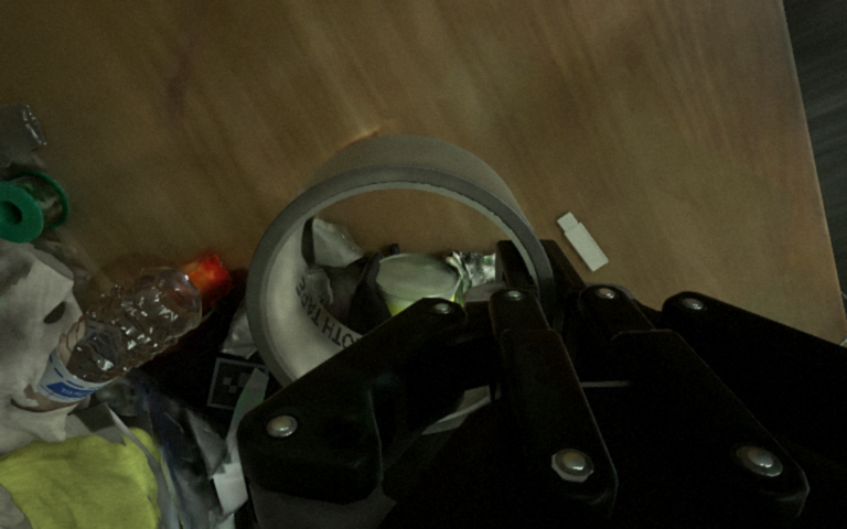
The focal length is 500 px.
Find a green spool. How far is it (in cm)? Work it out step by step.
Position in the image: (38, 208)
Endpoints: (34, 169), (34, 239)
Size in the image = 239 - 169 = 70 px
Physical size: about 5.6 cm
Distance = focal length * physical size / size in the image = 500 * 5.6 / 70 = 40.0 cm
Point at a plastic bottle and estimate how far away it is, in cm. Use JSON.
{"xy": [131, 314], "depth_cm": 36.8}
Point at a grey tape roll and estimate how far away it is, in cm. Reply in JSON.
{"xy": [301, 336], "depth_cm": 16.5}
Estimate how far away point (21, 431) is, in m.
0.45
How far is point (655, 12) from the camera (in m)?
0.33
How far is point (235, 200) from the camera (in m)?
0.39
